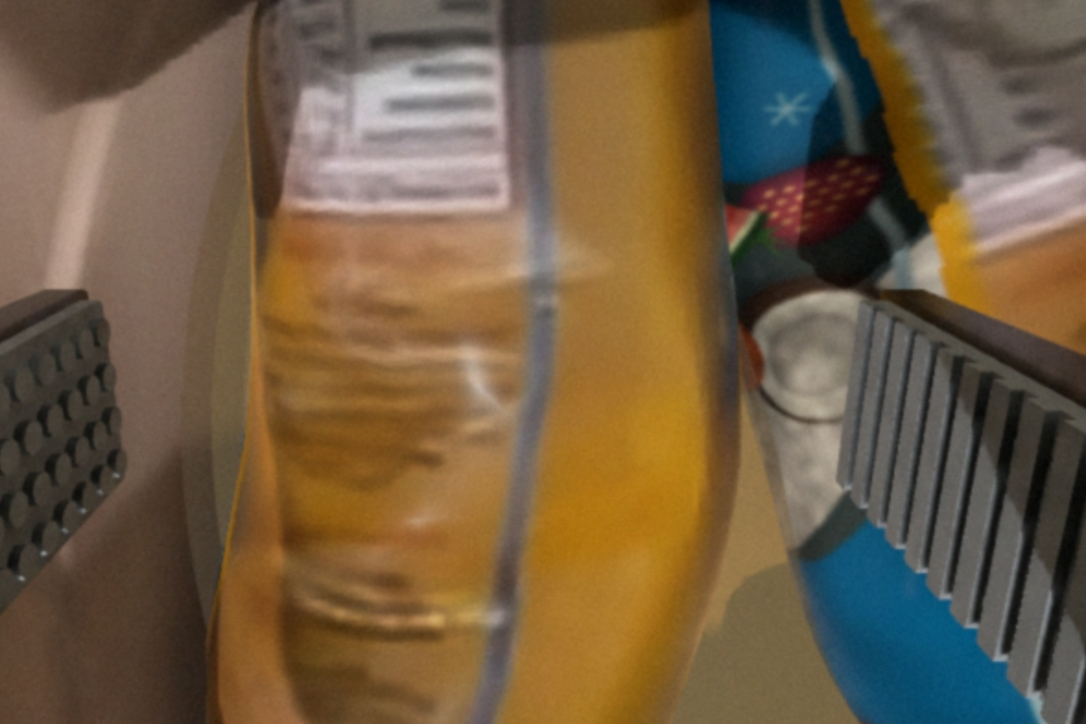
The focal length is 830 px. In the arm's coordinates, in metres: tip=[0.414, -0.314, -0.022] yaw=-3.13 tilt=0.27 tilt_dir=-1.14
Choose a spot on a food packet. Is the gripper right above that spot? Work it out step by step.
Food packet: pixel (546, 378)
Going straight down, the gripper lands at: (497, 346)
Offset right in the image: about 0.007 m
Offset up in the image: about -0.005 m
Image right, in the arm's axes = (cos(yaw), sin(yaw)) = (cos(-3.13), sin(-3.13)) = (-1.000, -0.012)
Image up, in the arm's axes = (-sin(yaw), cos(yaw)) = (0.012, -1.000)
Move = offset right * image right + offset up * image up = 0.007 * (-1.000, -0.012) + (-0.005) * (0.012, -1.000) = (-0.007, 0.005) m
New position = tip + move = (0.414, -0.314) + (-0.007, 0.005) = (0.407, -0.309) m
Distance to move = sqrt((-0.007)^2 + 0.005^2) = 0.009 m
Lined up (within 0.02 m)? 0.009 < 0.02, so yes
